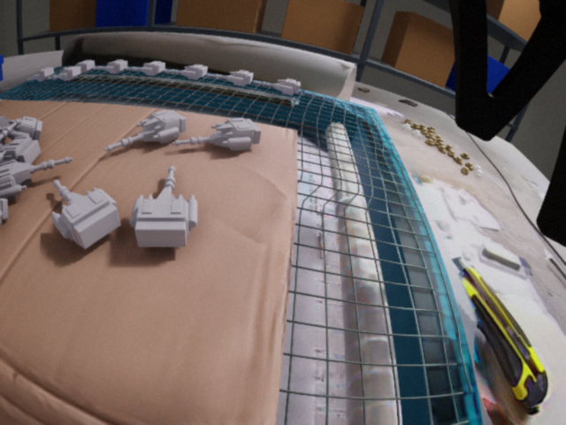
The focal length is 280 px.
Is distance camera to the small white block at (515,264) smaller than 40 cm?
Yes
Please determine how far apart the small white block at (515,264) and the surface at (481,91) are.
Close to 31.7 cm.
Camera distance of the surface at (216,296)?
Somewhere near 11.8 cm.
